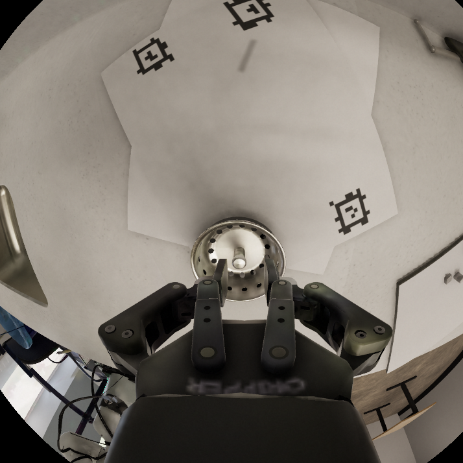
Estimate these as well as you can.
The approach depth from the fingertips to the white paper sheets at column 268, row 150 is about 1 inch.
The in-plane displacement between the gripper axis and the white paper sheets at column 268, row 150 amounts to 1 inch right and 4 inches up.
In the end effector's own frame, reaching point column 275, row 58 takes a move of 1 inch right, 7 inches up and 1 inch forward.
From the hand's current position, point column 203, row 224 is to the left.
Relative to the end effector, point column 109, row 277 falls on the left.
